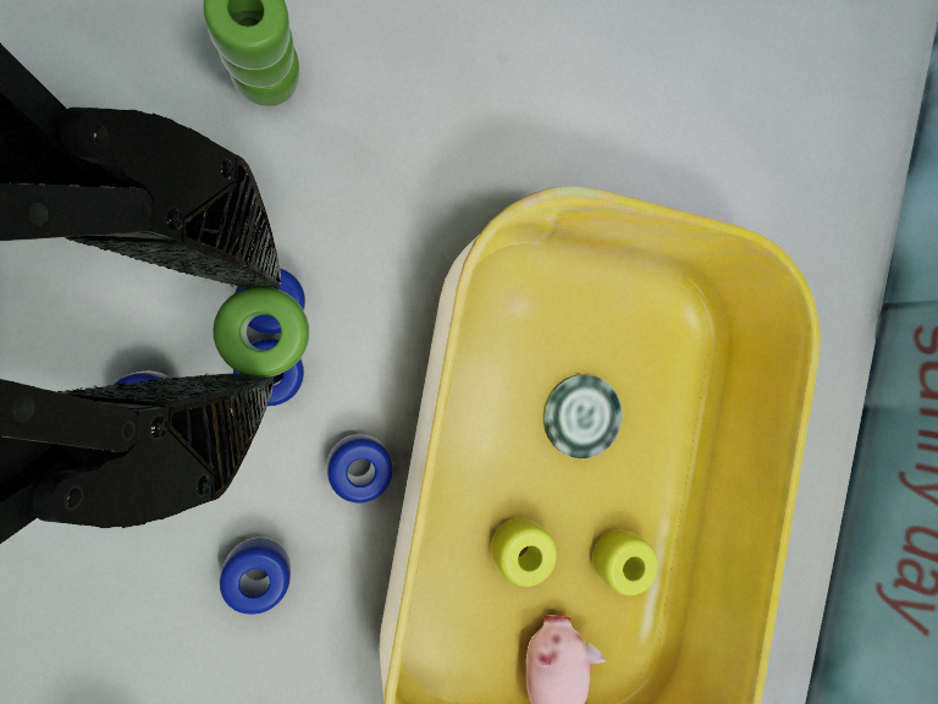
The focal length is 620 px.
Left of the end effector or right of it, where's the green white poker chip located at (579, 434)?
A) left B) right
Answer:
B) right
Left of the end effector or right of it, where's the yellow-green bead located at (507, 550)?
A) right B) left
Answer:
A) right
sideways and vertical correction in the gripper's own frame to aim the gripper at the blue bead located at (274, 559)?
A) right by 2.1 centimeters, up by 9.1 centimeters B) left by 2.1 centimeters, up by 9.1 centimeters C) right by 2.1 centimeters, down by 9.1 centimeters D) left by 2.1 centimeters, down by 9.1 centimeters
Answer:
D) left by 2.1 centimeters, down by 9.1 centimeters
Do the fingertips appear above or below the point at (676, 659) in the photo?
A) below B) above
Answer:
B) above
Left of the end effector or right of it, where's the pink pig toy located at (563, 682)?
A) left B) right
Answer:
B) right
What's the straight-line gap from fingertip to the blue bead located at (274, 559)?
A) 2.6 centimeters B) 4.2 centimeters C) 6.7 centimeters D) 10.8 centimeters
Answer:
D) 10.8 centimeters
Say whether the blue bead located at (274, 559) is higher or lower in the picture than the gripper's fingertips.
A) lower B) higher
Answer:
A) lower
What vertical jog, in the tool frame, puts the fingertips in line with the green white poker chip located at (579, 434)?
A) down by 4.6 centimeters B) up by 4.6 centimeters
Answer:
A) down by 4.6 centimeters
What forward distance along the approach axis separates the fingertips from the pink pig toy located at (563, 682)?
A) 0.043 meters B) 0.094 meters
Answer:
B) 0.094 meters
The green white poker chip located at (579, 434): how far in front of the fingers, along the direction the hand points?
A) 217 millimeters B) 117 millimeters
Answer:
B) 117 millimeters
